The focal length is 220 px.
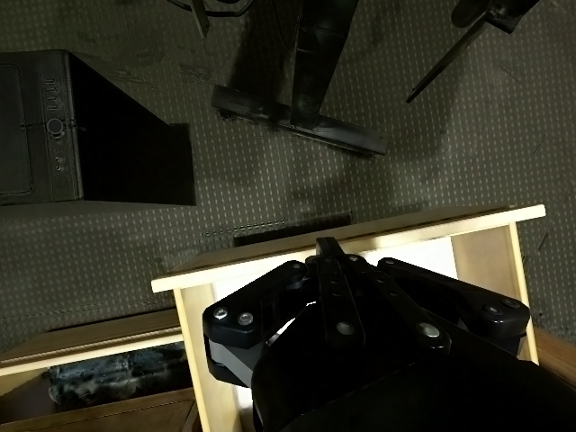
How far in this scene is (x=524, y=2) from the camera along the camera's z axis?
14.5cm

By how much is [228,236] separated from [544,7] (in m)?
1.463

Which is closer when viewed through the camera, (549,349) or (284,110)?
(549,349)

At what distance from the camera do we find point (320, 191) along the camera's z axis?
818 mm

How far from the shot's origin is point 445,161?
82.8 centimetres

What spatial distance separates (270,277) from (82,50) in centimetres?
116.3

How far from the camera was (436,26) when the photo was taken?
0.813 metres

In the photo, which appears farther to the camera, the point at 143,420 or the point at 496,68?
the point at 496,68

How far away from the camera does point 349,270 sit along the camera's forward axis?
11.4 centimetres

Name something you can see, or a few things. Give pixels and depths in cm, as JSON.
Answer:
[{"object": "black box", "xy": [74, 164], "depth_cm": 34.3}]

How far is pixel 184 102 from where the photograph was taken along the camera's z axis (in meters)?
0.794

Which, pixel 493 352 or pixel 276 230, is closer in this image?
pixel 493 352

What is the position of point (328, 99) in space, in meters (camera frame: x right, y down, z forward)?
(0.148, -0.430, 0.809)

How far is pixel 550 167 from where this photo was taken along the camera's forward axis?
84.1cm

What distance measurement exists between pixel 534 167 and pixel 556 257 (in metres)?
0.361

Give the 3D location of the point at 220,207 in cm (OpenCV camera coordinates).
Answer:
(-24.7, -3.2, 80.9)

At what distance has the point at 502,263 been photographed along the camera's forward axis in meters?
0.401
